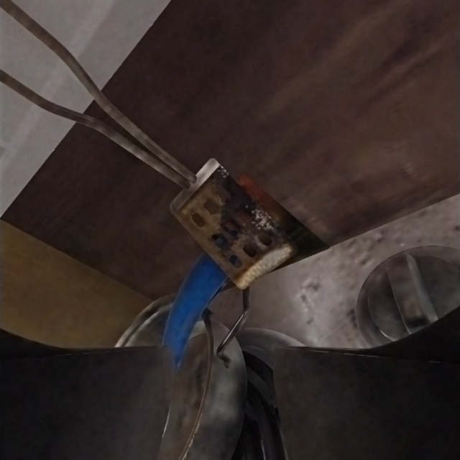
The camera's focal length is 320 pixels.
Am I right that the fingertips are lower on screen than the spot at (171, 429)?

No.

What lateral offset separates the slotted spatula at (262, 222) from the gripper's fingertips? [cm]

1.2 cm right or so.

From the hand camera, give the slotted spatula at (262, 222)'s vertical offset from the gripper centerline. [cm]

Jog 3.9 cm up.

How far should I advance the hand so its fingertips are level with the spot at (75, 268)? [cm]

Still 11.2 cm.

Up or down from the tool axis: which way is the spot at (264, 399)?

To aim directly at the spot at (264, 399), the end effector must shift, in its own frame, down.

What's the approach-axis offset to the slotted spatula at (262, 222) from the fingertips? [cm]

Roughly 1.8 cm ahead of the tips.

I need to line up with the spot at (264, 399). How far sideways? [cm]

1.7 cm right to line up with the spot at (264, 399).

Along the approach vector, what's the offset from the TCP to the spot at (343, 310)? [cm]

About 4.9 cm, forward only.

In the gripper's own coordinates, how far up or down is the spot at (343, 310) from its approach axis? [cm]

The up/down offset of the spot at (343, 310) from the tool axis, in the gripper frame, is 1.8 cm down.

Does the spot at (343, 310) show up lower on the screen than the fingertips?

No.

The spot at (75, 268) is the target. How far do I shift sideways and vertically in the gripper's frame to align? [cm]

To center the spot at (75, 268) on the tool axis, the gripper moves 10.2 cm left and 3.1 cm down.

